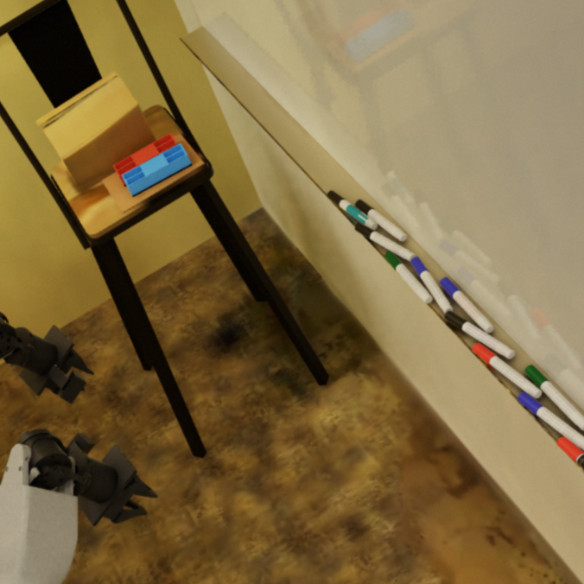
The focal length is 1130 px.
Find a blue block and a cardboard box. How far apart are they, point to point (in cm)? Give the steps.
Blue block: at (142, 172), depth ≈ 242.5 cm
Cardboard box: at (81, 150), depth ≈ 247.2 cm
Offset across the image ≈ 14.5 cm
Depth offset = 247.2 − 242.5 = 4.7 cm
Straight-line distance = √(offset across the image² + depth offset²) = √(14.5² + 4.7²) = 15.2 cm
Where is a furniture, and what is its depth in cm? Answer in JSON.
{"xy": [100, 214], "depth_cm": 244.7}
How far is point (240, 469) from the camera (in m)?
2.842
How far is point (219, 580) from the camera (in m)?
2.666
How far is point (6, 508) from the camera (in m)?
1.495
